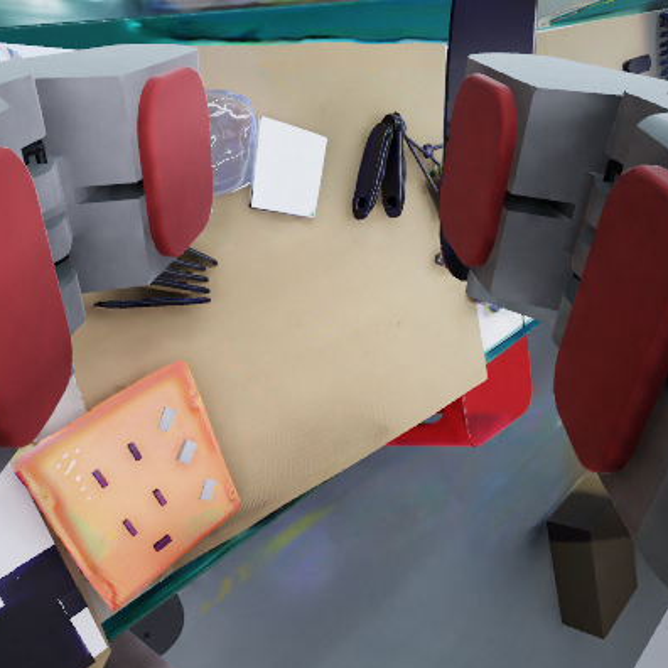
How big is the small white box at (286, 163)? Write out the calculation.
Physical size ~ 8.3 cm
Opposite edges: (279, 212), (293, 126)
Size in the image = sqrt((293 - 279)**2 + (212 - 126)**2) = 87 px
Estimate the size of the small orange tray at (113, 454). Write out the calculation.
Physical size ~ 14.7 cm
Opposite edges: (60, 537), (213, 431)
Size in the image = sqrt((213 - 60)**2 + (537 - 431)**2) = 186 px
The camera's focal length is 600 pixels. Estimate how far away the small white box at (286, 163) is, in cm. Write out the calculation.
Distance from the camera = focal length * physical size / size in the image = 600 * 8.3 / 87 = 57.2 cm
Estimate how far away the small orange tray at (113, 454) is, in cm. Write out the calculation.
Distance from the camera = focal length * physical size / size in the image = 600 * 14.7 / 186 = 47.4 cm
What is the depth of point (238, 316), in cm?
55.7
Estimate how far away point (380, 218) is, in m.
0.670
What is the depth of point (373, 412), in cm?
69.3
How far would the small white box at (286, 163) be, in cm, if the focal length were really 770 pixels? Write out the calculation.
Distance from the camera = focal length * physical size / size in the image = 770 * 8.3 / 87 = 73.5 cm
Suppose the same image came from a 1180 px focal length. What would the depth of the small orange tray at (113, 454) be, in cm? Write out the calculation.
Distance from the camera = focal length * physical size / size in the image = 1180 * 14.7 / 186 = 93.3 cm
